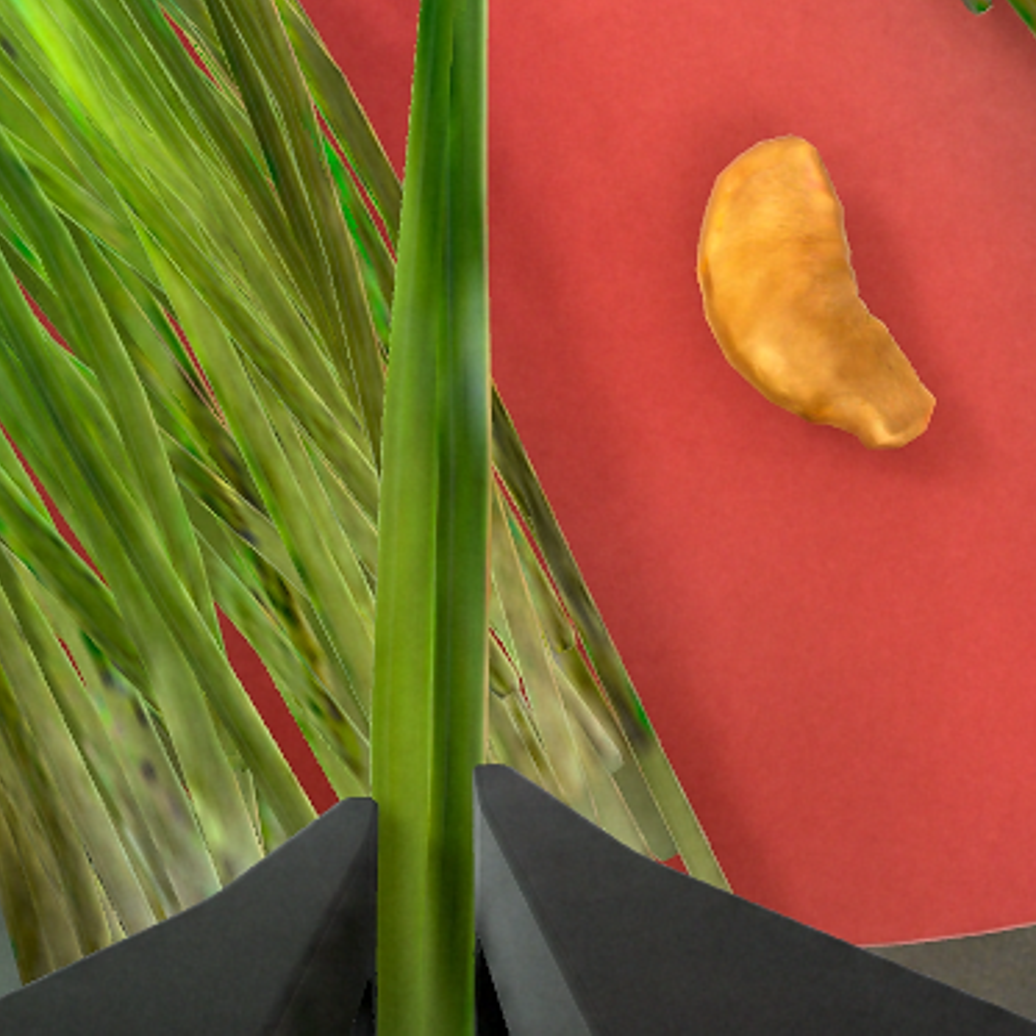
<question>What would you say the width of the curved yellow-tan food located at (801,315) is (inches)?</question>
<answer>~0.8 in</answer>
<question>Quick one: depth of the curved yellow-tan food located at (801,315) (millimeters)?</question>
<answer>~187 mm</answer>
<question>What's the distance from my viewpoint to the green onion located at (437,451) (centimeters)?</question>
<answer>~10.9 cm</answer>
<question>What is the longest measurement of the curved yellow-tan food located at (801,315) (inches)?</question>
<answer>~1.7 in</answer>
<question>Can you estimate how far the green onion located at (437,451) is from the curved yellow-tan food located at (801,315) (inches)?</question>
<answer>~3.7 in</answer>
